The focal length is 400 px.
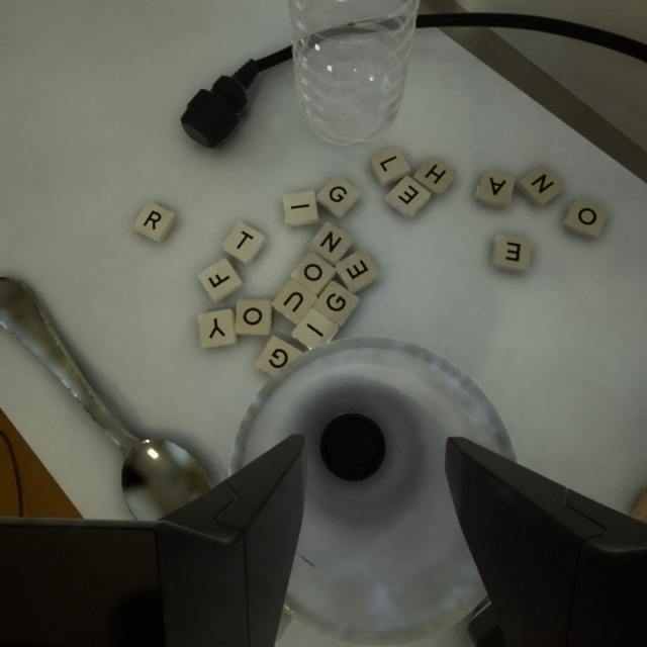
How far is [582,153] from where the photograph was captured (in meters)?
0.241

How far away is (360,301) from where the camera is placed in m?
0.226

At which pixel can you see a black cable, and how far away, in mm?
(215, 118), 233 mm

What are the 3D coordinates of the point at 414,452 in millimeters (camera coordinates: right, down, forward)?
(46, 65, 199)

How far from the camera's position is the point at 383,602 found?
119 mm

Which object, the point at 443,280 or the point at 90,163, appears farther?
the point at 90,163

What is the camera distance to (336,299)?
22.1 centimetres

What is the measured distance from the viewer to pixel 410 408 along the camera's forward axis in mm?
197

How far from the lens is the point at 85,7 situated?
0.922 feet

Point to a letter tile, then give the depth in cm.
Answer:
[258, 312], 22.1 cm

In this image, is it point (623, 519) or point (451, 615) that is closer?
point (623, 519)

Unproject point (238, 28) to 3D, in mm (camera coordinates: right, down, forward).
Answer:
(-58, -202, 272)

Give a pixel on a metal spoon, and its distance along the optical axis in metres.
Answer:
(146, 486), 0.205 metres

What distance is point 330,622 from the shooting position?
0.346 ft

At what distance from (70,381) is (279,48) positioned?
0.247 meters

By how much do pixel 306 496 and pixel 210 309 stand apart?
0.373 ft

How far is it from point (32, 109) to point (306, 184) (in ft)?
0.630

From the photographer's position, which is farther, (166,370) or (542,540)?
(166,370)

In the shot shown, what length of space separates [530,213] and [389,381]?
13.7 cm

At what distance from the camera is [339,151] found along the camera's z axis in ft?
0.813
